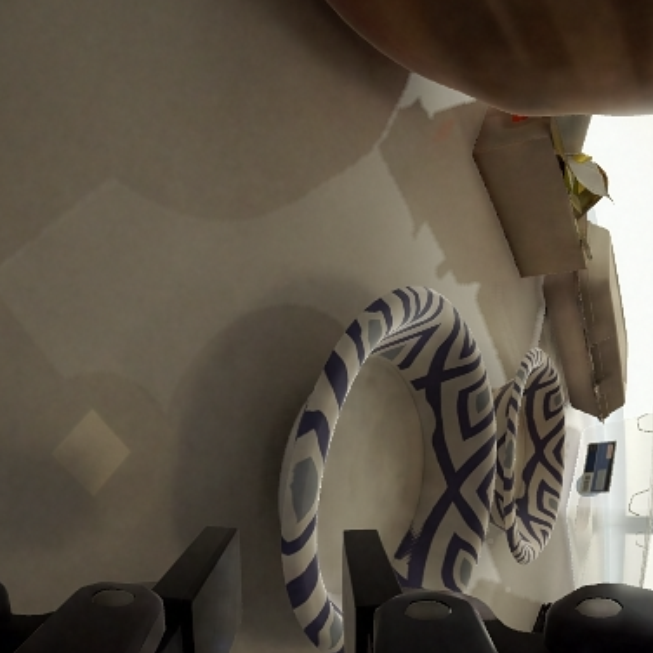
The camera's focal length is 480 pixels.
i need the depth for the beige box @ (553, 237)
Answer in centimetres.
35.8 centimetres
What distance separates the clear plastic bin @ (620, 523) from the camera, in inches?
18.6 inches
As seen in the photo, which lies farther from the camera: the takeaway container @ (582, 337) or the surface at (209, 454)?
The takeaway container @ (582, 337)
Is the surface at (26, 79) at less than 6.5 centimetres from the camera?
No
